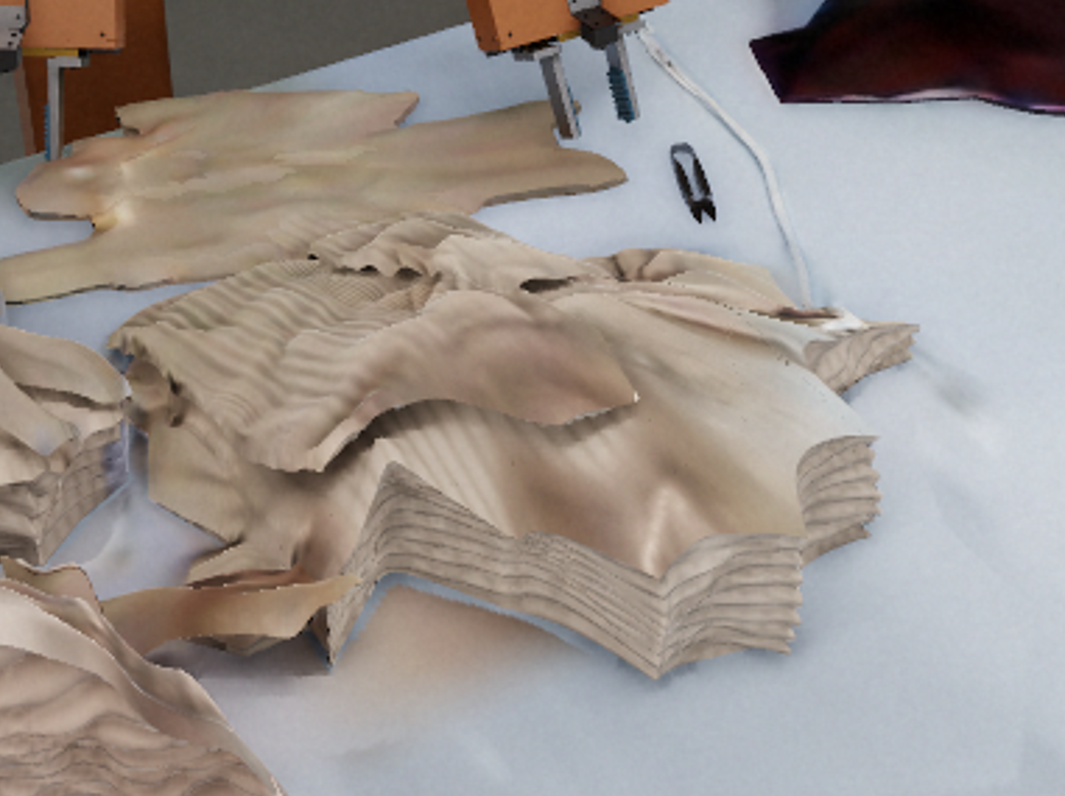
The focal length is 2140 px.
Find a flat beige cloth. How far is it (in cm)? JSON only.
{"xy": [233, 155], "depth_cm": 171.3}
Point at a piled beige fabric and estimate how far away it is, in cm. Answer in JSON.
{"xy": [691, 543], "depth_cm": 129.3}
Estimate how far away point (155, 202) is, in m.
1.662
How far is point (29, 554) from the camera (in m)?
1.373
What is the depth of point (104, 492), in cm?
142.6
